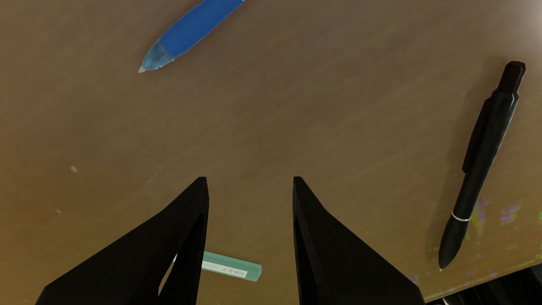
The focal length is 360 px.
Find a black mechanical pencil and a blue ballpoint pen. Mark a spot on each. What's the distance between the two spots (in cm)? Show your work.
Black mechanical pencil: at (500, 112), depth ≈ 16.6 cm
Blue ballpoint pen: at (162, 50), depth ≈ 15.0 cm
Difference in the image plane ≈ 15.2 cm
Depth difference = 16.6 - 15.0 = 1.6 cm
Distance = sqrt(difference in the image plane^2 + depth difference^2) = sqrt(15.2^2 + 1.6^2) = 15.3 cm
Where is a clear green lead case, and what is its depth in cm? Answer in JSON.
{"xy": [239, 270], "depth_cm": 23.3}
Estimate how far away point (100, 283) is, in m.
0.077
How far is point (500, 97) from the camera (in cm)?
16.3
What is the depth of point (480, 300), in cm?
49.0
